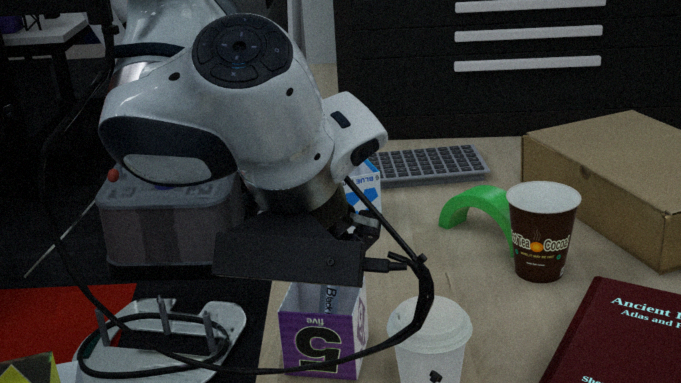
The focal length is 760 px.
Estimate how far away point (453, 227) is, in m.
1.102
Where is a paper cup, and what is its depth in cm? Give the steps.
Pixel: (556, 205)
Edge pixels: (543, 180), (543, 283)
Size in the image = 283 − 180 = 103 px
True size ≈ 13.1 cm
Depth = focal length × true size ÷ size in the image = 760 × 13.1 ÷ 103 = 96.7 cm
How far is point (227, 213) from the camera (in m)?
2.655
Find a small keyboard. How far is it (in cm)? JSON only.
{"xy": [461, 165], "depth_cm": 124.8}
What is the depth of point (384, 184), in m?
1.231
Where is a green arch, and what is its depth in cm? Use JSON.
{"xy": [493, 199], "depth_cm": 102.2}
